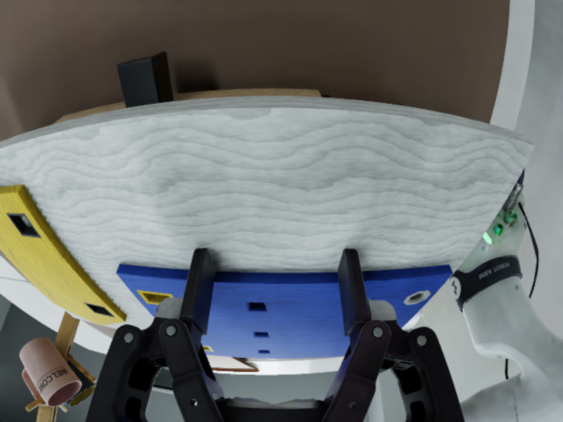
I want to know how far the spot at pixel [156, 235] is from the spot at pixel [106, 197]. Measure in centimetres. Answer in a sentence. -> Going straight from the spot at pixel [156, 235] to the spot at pixel [106, 197] covers 3.1 cm.
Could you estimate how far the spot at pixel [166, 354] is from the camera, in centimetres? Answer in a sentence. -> Seen from the camera, the spot at pixel [166, 354] lies at a depth of 7.7 cm.
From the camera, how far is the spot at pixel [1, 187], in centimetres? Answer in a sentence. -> In this image, the depth of the spot at pixel [1, 187] is roughly 8.7 cm.
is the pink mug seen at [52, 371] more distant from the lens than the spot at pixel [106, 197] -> yes
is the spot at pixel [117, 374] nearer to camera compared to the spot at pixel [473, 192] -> yes
